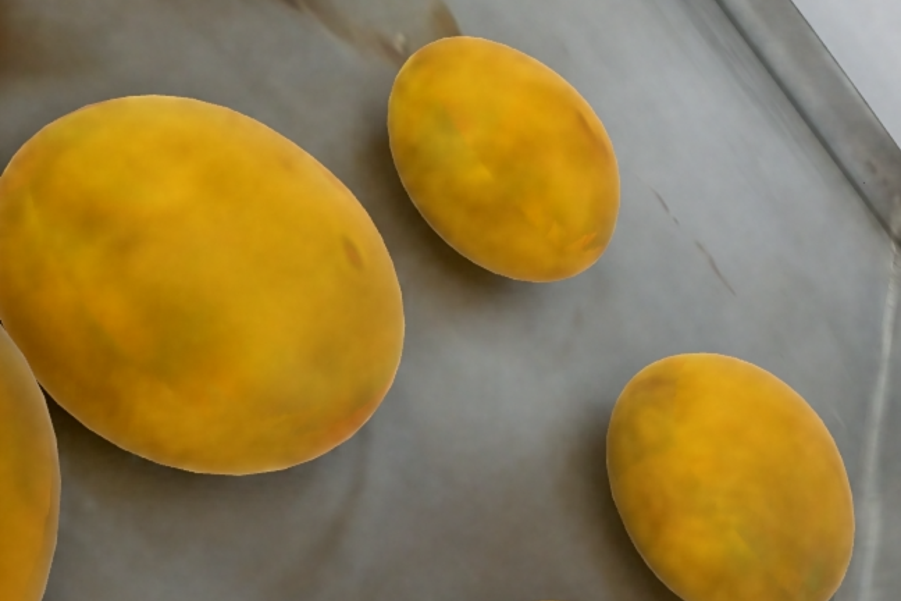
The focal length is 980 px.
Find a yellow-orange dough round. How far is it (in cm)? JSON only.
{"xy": [737, 441], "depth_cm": 22.3}
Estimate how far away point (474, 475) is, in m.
0.211
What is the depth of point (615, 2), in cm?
45.0
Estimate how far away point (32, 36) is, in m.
0.185
